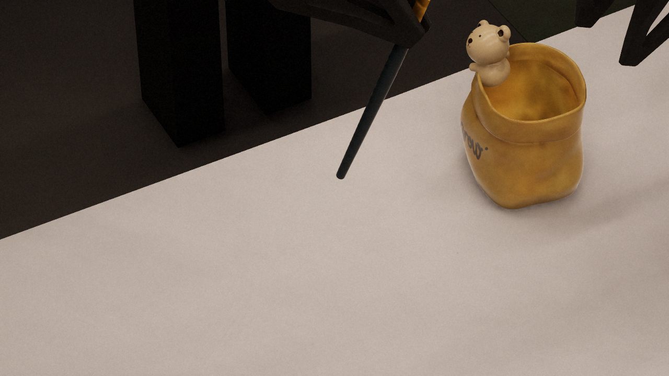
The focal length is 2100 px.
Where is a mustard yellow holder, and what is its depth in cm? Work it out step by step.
Position in the image: (519, 155)
Endpoints: (519, 208), (525, 42)
Apparent size = sqrt((525 - 519)^2 + (208 - 42)^2) = 166 px
True size ≈ 10.5 cm
Distance = focal length * true size / apparent size = 2100 * 10.5 / 166 = 132.8 cm
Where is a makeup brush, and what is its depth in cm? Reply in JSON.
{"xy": [394, 59], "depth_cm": 112.1}
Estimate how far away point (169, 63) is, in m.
1.93
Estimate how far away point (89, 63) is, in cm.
208.0
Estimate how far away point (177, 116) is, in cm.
196.5
